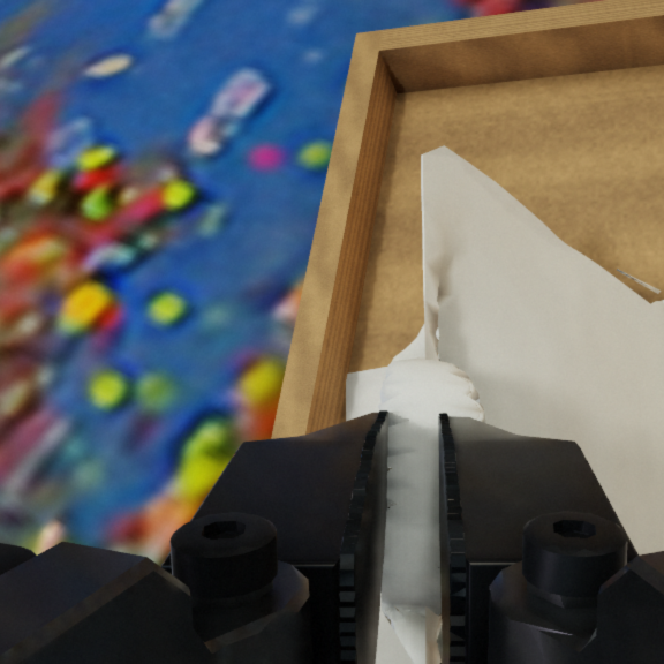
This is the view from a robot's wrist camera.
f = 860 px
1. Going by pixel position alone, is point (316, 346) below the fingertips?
no
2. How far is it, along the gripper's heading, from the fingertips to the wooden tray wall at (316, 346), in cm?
7.6
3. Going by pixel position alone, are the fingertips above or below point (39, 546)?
above
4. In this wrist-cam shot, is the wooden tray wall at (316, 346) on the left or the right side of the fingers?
left
